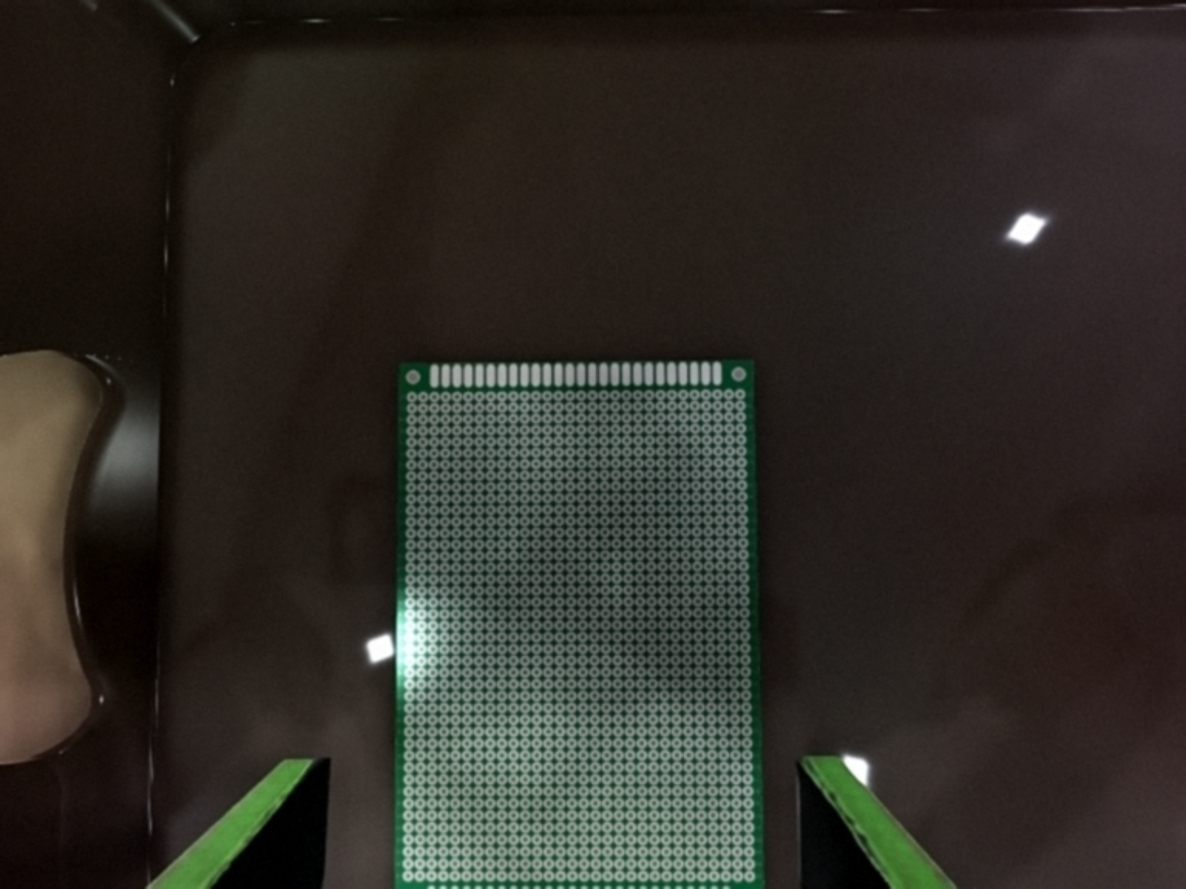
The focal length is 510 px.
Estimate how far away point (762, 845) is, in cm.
11.1
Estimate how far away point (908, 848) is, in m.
0.071
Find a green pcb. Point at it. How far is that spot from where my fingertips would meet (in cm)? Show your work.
Where the fingertips would meet: at (566, 773), depth ≈ 10.7 cm
Green pcb: at (603, 581), depth ≈ 11.4 cm
Forward = object depth − fingertip depth = 11.4 − 10.7 = 0.7 cm
Right of the fingertips ≈ 0.8 cm
Down from the fingertips ≈ -3.9 cm
Distance = √(forward² + right² + down²) = √(0.7² + 0.8² + (-3.9)²) = 4.0 cm
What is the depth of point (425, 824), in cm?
11.2
